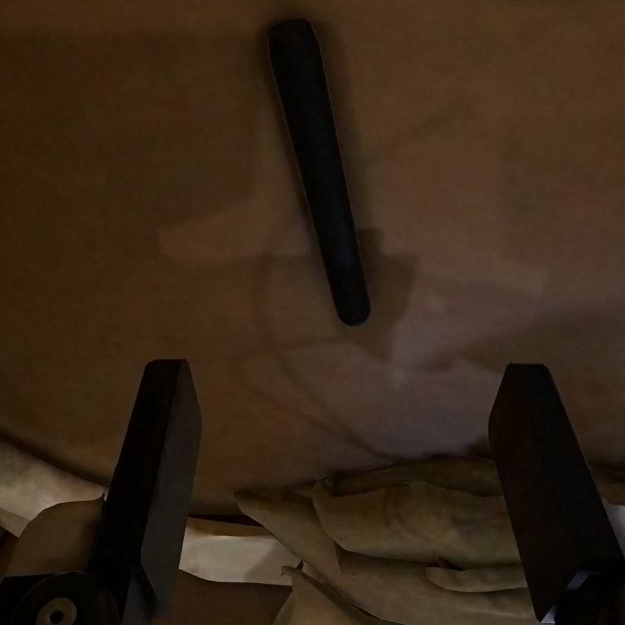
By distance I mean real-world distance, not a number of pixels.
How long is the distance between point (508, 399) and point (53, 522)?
0.077 metres

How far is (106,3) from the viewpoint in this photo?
0.116 m

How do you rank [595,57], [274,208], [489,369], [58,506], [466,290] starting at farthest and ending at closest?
[489,369] > [466,290] > [274,208] > [595,57] > [58,506]

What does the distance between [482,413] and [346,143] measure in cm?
13.9

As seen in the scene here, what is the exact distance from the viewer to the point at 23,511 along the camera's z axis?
11.83 inches

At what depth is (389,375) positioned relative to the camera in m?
0.218

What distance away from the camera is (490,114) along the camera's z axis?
0.436 feet

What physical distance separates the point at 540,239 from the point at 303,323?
81 millimetres

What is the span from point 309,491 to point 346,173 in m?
0.221

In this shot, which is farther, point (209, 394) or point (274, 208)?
point (209, 394)

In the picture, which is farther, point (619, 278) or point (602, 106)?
point (619, 278)

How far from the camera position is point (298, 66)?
0.366 feet

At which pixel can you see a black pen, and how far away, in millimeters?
[318,125], 122 millimeters

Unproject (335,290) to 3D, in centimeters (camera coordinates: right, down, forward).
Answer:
(0.7, -0.6, 16.1)

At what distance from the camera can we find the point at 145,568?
7.7cm

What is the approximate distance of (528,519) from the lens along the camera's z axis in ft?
0.299

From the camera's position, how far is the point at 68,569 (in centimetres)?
7.6

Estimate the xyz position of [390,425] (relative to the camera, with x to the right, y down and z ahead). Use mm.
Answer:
(35, 51, 252)
